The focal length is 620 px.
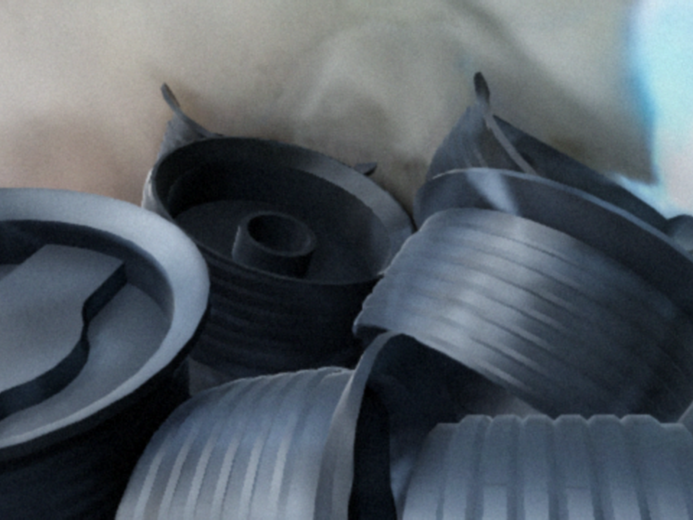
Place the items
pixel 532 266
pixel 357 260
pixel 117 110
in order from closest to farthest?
1. pixel 532 266
2. pixel 357 260
3. pixel 117 110

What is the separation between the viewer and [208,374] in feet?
0.453

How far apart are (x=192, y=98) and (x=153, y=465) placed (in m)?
0.139

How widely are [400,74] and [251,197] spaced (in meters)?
0.056

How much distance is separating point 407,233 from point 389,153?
0.057 meters

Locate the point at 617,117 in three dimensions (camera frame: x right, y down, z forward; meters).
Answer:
(0.062, -0.033, 0.144)

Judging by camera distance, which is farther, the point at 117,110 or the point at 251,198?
the point at 117,110

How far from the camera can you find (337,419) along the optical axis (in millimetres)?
78

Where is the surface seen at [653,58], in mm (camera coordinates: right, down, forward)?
(61, -40, 125)

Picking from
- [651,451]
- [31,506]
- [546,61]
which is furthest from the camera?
[546,61]

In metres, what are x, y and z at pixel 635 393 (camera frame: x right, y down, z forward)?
(0.048, 0.022, 0.104)

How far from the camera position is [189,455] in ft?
0.276

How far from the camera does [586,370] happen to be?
10.2 cm

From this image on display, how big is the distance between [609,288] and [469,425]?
0.043 m

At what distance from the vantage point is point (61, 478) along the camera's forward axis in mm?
88

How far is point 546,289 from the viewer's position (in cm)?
10.6

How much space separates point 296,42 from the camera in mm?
189

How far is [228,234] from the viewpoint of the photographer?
164 millimetres

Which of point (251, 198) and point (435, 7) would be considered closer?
point (435, 7)

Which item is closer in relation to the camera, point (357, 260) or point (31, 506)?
point (31, 506)

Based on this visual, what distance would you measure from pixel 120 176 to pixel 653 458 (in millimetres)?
185

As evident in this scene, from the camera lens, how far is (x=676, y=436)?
70 millimetres

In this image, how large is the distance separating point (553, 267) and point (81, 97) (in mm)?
160
